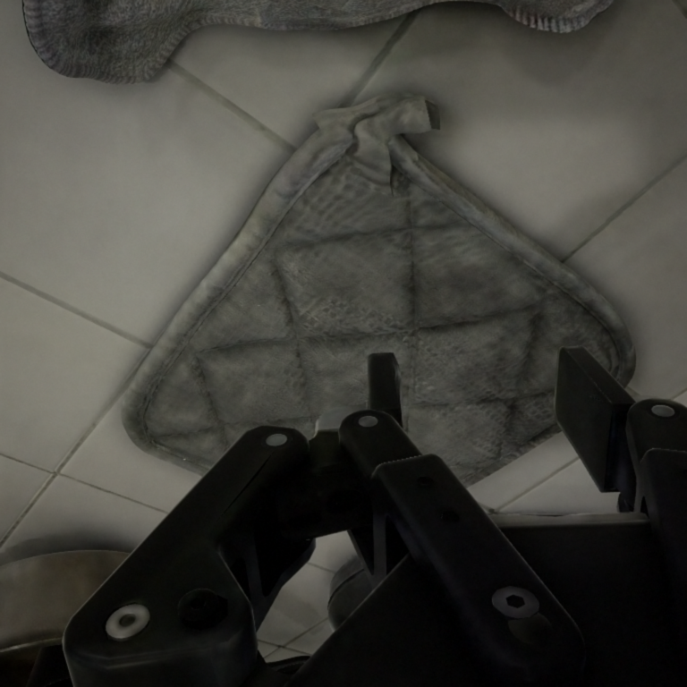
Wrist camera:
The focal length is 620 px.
sensor-to-surface at [396, 395] distance (cm) = 14.0
the surface at [116, 140] compared to the surface at [11, 587], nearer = surface at [116, 140]
closer to camera (the surface at [40, 275] vs the surface at [375, 599]) = surface at [375, 599]
Distance (the surface at [55, 177], the surface at [11, 587]) (cm) = 22.9
